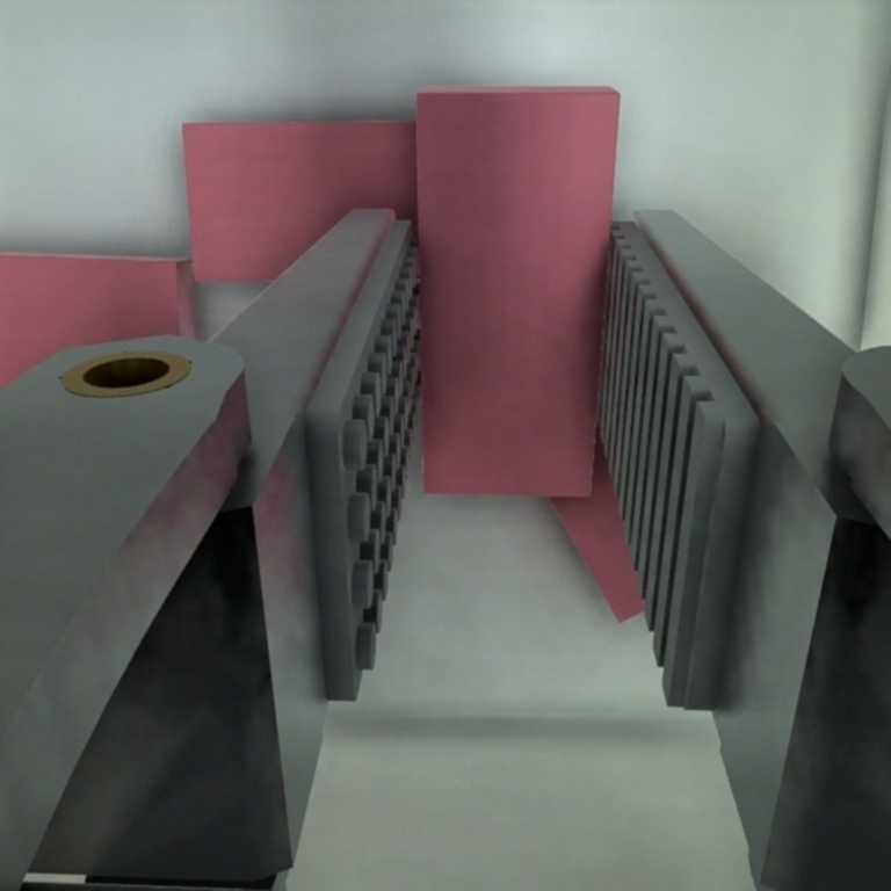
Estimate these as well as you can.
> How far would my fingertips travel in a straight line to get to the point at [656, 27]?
4.9 cm
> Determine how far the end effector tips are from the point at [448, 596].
5.4 cm
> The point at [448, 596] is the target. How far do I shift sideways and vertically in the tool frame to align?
0.8 cm to the left; 5.0 cm down
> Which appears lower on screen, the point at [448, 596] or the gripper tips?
the point at [448, 596]
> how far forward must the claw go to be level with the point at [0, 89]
2.9 cm
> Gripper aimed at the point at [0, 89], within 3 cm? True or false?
false
